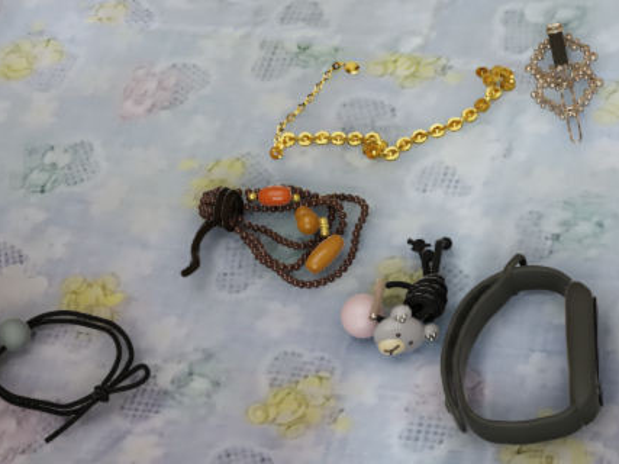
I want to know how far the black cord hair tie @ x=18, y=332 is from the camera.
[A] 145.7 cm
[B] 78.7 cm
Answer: B
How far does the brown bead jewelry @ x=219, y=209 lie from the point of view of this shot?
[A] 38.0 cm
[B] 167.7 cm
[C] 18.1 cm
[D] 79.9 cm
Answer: D
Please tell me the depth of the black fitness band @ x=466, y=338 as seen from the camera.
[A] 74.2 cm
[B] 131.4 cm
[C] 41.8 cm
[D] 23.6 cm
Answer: A
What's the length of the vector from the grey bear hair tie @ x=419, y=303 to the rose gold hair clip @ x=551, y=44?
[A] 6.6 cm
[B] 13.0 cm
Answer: B
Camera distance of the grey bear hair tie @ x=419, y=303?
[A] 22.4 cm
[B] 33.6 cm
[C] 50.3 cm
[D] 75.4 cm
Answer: D
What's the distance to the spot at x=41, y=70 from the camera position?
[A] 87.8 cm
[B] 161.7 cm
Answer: A
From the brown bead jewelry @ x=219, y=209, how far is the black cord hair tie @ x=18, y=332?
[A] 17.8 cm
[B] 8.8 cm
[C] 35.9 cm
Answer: B
